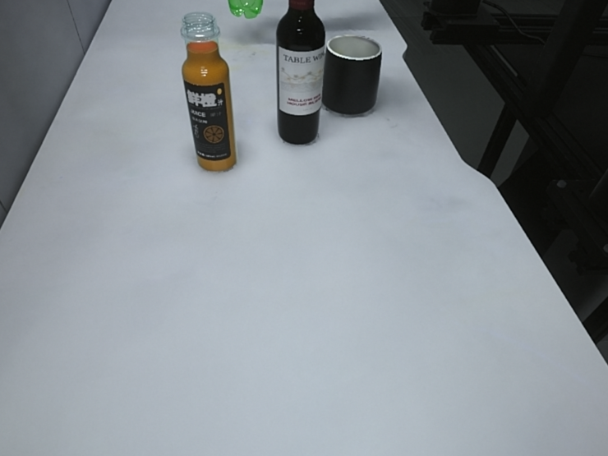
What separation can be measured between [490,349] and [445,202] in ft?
0.664

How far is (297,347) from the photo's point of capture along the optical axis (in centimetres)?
40.1

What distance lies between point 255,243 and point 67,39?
1.697 feet

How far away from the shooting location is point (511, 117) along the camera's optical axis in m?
1.047

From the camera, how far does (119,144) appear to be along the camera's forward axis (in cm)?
60.0

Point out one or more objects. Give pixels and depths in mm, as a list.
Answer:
- dark red wine bottle (301, 28): 498 mm
- orange juice bottle (211, 119): 507 mm
- black mug (355, 76): 621 mm

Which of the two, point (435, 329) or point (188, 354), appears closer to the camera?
point (188, 354)

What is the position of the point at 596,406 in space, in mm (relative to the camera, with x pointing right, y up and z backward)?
(255, -156, -373)

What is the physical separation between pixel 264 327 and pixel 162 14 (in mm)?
780

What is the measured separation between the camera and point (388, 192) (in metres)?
0.553

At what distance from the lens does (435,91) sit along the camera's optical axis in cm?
222.4

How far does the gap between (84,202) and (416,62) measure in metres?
2.313

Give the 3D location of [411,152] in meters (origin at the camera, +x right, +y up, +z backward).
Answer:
(0.153, 0.108, -0.614)

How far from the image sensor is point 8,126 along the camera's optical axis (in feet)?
1.717

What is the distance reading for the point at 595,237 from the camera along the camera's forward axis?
46.5cm

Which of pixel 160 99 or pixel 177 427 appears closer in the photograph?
pixel 177 427

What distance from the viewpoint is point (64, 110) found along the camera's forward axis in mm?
651
